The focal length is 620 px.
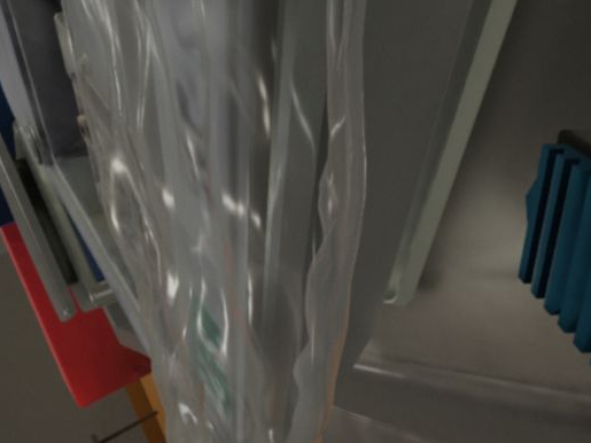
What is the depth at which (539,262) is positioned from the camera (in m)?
0.084

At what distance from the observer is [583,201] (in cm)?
7.5

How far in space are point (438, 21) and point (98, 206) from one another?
8.39 inches

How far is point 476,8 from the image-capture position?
7.40 inches

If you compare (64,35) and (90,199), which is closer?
(64,35)

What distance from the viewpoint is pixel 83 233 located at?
0.312 metres

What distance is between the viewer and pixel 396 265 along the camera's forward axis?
283mm

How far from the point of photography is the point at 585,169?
0.074 metres

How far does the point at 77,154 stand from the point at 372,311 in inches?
7.23

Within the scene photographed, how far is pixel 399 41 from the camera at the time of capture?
0.116 metres

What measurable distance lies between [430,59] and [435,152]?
0.292 ft

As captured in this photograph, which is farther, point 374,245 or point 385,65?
point 374,245

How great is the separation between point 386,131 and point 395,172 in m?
0.029

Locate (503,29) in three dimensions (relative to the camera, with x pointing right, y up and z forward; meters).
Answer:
(0.062, 0.057, 0.184)

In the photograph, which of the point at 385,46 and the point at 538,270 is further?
the point at 385,46

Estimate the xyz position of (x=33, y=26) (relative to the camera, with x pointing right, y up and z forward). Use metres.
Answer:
(-0.116, 0.087, 0.269)

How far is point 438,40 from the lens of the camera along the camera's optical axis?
0.143m
